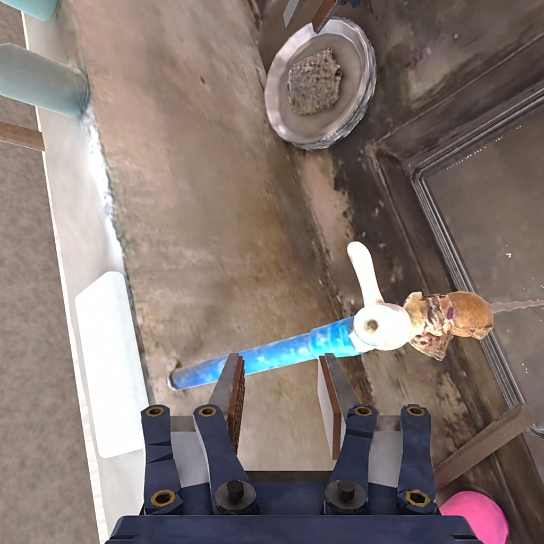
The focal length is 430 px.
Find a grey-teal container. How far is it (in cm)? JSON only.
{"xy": [27, 67], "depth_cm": 44.4}
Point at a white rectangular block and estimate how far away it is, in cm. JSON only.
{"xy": [120, 357], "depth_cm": 39.6}
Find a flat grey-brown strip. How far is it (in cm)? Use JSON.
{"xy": [516, 418], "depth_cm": 54.3}
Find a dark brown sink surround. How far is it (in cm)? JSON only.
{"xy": [504, 67], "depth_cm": 58.3}
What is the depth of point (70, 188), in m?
0.518
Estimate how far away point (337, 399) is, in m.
0.168
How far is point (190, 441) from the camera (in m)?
0.147
